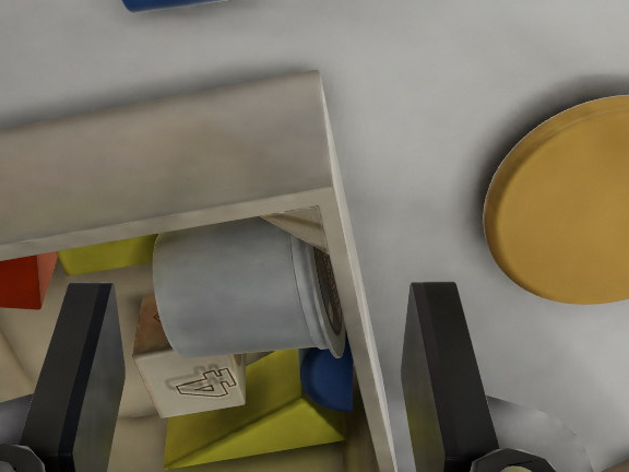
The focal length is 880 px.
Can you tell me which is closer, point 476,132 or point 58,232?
point 58,232

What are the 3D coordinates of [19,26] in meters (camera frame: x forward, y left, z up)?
(0.244, 0.082, 0.058)

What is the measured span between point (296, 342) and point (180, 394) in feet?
0.22

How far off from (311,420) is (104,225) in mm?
119

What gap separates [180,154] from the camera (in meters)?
0.23

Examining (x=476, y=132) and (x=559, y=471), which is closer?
(x=559, y=471)

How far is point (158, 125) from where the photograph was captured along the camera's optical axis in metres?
0.25

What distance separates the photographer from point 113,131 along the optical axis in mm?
248

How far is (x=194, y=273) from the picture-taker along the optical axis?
0.23 meters

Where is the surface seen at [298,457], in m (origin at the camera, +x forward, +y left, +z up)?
(0.307, 0.006, -0.077)

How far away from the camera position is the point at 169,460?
31.1 centimetres

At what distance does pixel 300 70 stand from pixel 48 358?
0.15 metres

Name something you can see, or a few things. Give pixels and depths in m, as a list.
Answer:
- round disc (628,220): 0.270 m

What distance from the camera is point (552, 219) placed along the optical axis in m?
0.27

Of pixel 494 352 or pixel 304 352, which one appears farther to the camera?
pixel 494 352

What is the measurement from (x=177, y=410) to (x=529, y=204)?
13.0 cm

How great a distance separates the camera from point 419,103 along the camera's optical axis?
264 mm

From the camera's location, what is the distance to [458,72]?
258mm
